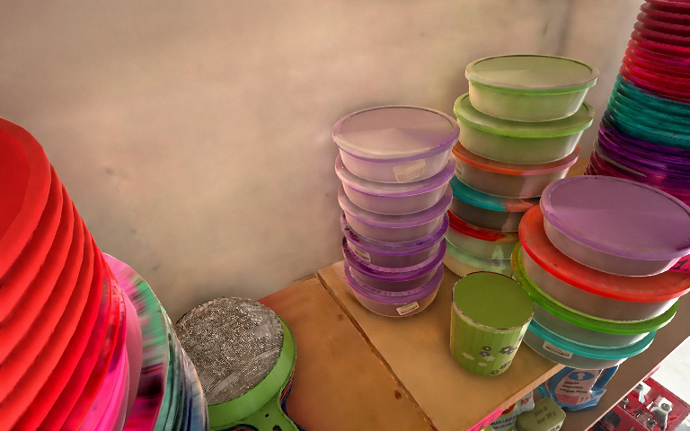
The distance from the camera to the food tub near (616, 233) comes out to 33.1 cm.
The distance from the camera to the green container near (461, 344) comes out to 39.6 cm.
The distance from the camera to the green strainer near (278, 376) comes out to 38.4 cm.
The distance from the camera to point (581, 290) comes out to 34.0 cm.
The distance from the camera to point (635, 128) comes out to 41.9 cm.
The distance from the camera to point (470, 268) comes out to 50.6 cm.
